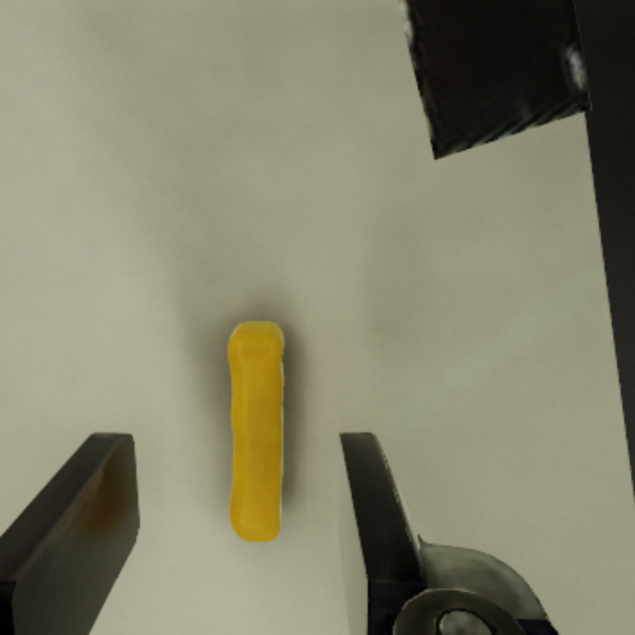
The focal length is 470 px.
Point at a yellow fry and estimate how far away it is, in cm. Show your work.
Location: (257, 508)
Edges: (255, 321), (255, 541)
Apparent size = 541 - 321 = 220 px
True size ≈ 5.3 cm
Distance = focal length × true size / apparent size = 470 × 5.3 / 220 = 11.3 cm
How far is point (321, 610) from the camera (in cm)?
13.5
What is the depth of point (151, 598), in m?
0.134
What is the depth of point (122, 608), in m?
0.134
